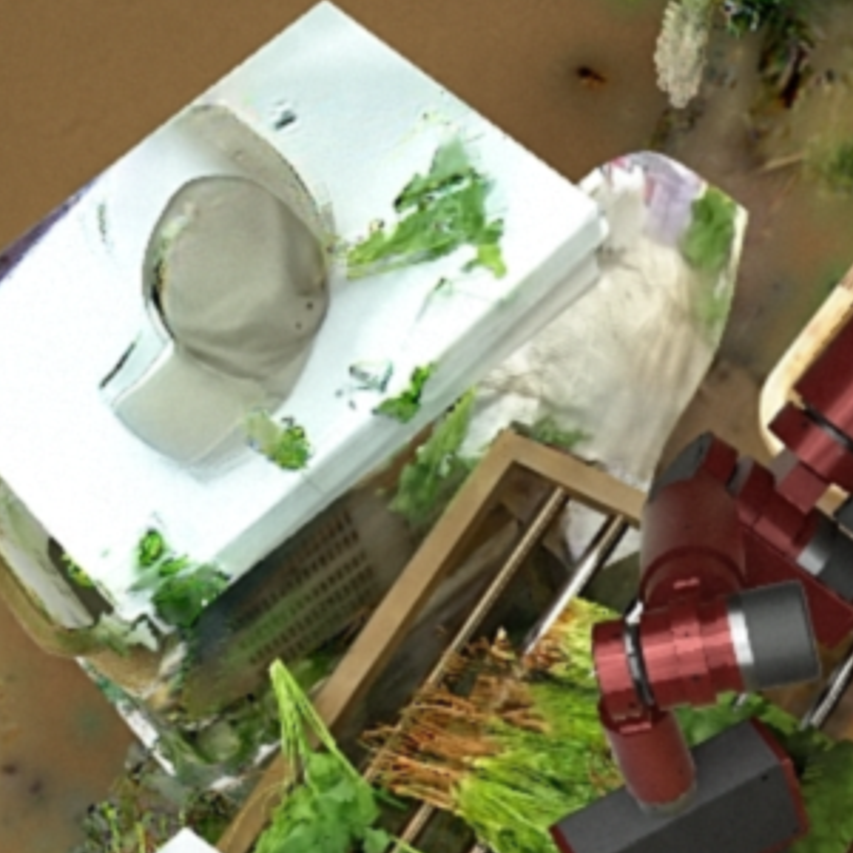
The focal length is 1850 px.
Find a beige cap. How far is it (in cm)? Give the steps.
Pixel: (223, 285)
Opposite edges: (114, 414), (292, 211)
Span in pixels = sqrt((292 - 114)^2 + (414 - 211)^2) = 270 px
Real span: about 25.2 cm
Distance = focal length * real span / span in pixels = 1850 * 25.2 / 270 = 172.7 cm
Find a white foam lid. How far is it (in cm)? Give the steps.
Pixel: (388, 439)
Opposite edges: (205, 583), (596, 265)
Span in pixels = sqrt((596 - 205)^2 + (583 - 265)^2) = 504 px
Real span: about 47.7 cm
Distance = focal length * real span / span in pixels = 1850 * 47.7 / 504 = 175.1 cm
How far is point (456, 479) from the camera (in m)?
2.026
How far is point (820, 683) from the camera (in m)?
2.345
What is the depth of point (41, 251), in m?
1.875
